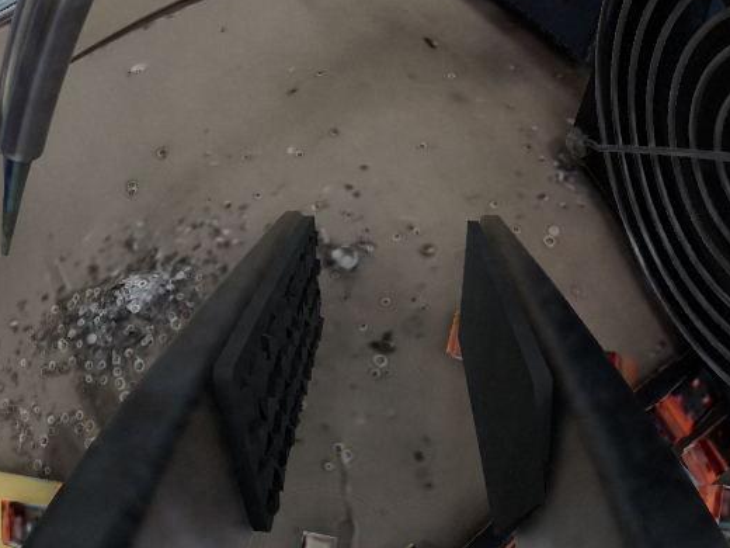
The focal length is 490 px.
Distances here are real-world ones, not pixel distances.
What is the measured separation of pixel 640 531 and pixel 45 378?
14.1 centimetres

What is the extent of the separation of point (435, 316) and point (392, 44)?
0.349ft

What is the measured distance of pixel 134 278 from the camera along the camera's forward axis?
12.3 centimetres

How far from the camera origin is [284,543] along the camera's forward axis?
0.318ft

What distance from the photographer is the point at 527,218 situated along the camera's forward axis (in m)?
0.134

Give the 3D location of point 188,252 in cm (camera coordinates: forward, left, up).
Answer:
(12.8, 4.9, 0.7)

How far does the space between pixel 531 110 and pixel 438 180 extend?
47 millimetres

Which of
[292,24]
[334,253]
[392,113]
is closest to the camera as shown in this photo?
[334,253]

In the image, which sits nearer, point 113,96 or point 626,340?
point 626,340

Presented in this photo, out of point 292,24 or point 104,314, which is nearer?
point 104,314

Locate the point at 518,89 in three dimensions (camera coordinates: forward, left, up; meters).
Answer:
(0.157, -0.053, 0.066)

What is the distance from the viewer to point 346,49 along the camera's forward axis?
0.538 ft

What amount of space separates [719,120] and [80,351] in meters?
0.163

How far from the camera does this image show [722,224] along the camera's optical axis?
86 millimetres

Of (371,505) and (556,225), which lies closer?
(371,505)

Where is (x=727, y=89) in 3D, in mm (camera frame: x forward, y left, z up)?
(75, -73, 40)

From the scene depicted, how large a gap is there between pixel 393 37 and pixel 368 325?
0.371 feet

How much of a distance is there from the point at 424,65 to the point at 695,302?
118mm

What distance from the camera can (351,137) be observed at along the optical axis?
146mm

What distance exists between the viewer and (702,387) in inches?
4.10

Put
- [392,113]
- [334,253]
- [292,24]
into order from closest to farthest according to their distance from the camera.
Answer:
[334,253] → [392,113] → [292,24]

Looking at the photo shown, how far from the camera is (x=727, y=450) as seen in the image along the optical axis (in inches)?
3.77

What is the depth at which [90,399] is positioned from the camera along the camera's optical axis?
0.366ft
